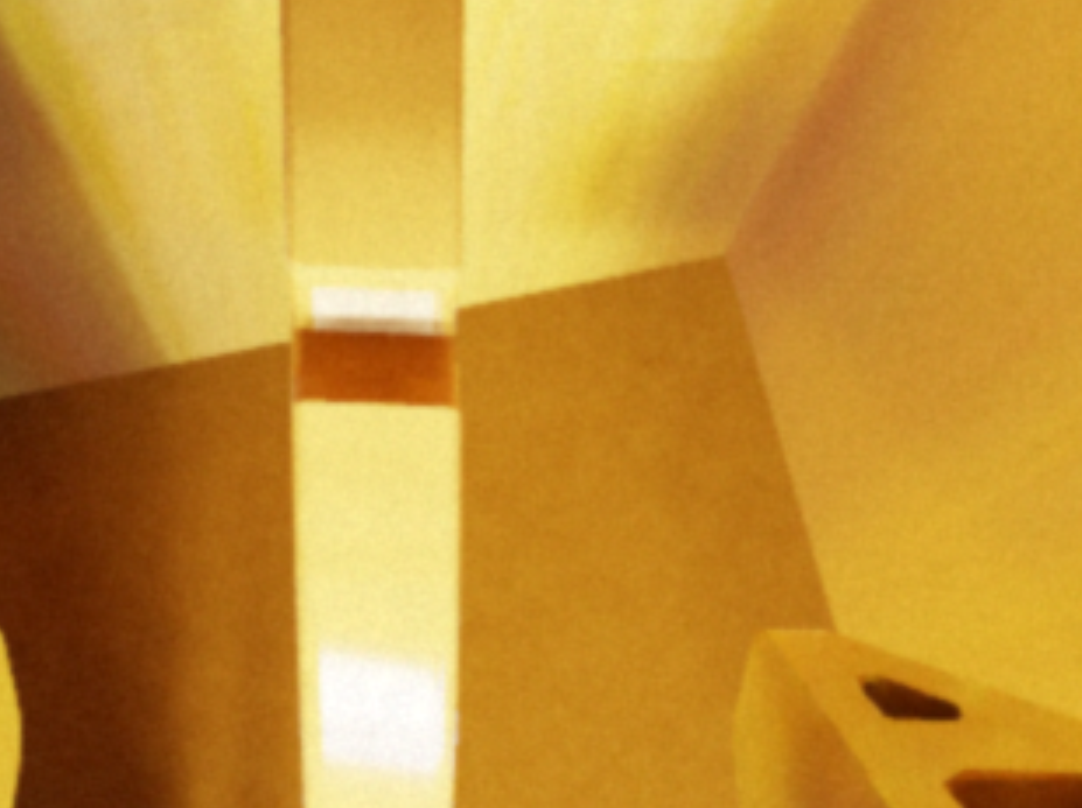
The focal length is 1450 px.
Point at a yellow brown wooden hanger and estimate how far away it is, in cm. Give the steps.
Position in the image: (379, 480)
Endpoints: (291, 379), (458, 379)
Apparent span = 458 - 291 = 167 px
Actual span ≈ 1.4 cm
Distance from the camera = focal length · actual span / apparent span = 1450 · 1.4 / 167 = 12.2 cm
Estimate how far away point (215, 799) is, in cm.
116.1
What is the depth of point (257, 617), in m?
1.197
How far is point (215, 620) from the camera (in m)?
1.197
